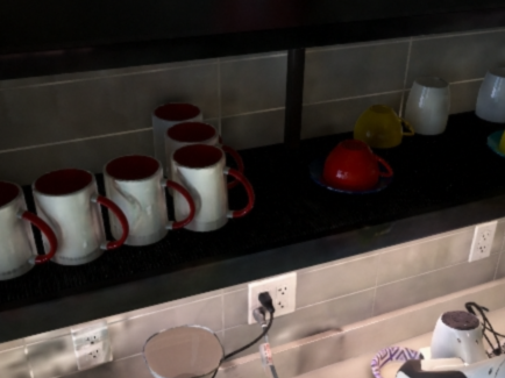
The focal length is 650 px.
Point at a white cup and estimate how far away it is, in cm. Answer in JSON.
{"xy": [420, 104], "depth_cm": 126.3}
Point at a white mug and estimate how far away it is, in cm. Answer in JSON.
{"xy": [71, 191], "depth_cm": 90.8}
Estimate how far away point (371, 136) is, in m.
1.221
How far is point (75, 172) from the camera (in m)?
0.894
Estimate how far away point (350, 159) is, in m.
1.057
